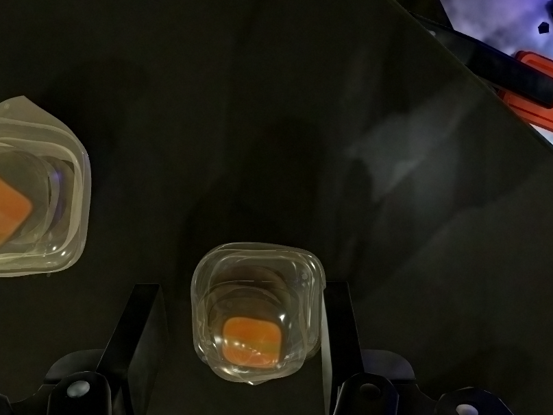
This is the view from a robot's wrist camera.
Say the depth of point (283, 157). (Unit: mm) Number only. 147
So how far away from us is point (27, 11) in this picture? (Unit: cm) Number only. 13.9
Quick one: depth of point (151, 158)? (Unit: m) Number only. 0.148
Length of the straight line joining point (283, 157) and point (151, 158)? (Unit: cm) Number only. 3.8
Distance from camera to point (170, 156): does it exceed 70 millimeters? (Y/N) Y.
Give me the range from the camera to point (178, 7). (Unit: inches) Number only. 5.5
